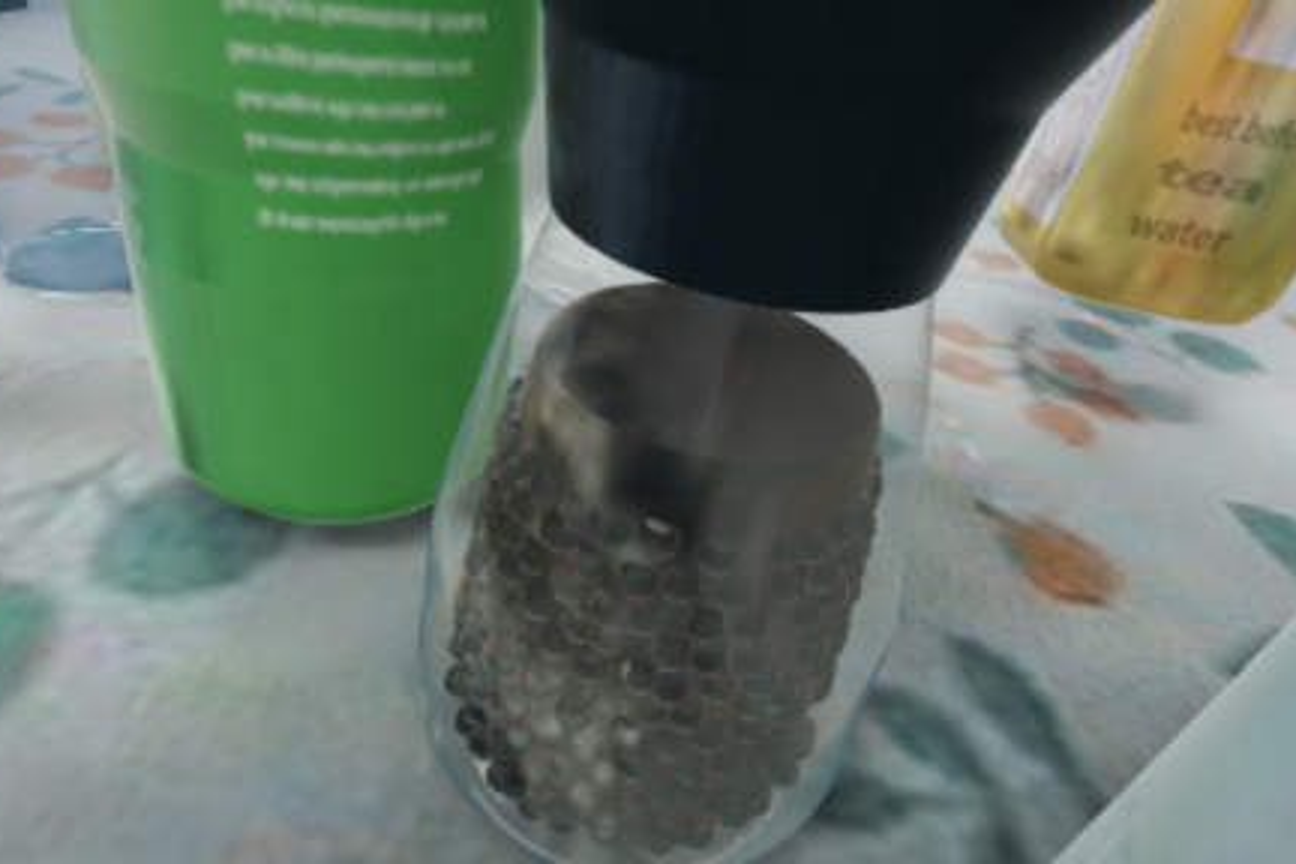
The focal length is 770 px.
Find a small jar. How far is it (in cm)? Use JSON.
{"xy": [664, 619], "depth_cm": 6.7}
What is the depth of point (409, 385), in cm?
11.7
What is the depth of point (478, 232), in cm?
11.3
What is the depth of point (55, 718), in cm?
10.0
